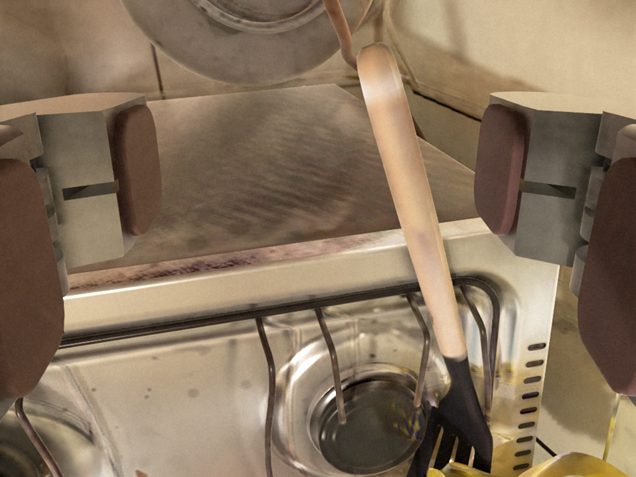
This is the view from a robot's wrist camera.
The black wire grate at 324,330 appears at a camera distance of 28.0 cm.
Comparing the spot at 49,289 and the black burner at 384,409, the smaller distance from the camera belongs to the spot at 49,289.
Measured point to point, the black burner at 384,409 and the black wire grate at 324,330 are 7.3 cm apart.
From the lens, the spot at 381,145 is about 24.8 cm away.
Between the spot at 527,476 and the spot at 18,393, the lens is nearest to the spot at 18,393.
Measured point to point, the spot at 527,476 and the spot at 17,250 are 37.2 cm apart.
Seen from the camera, the spot at 393,431 lies at a depth of 32.1 cm.
The Euclidean distance from the spot at 49,289 to the spot at 381,145 measures 19.4 cm.
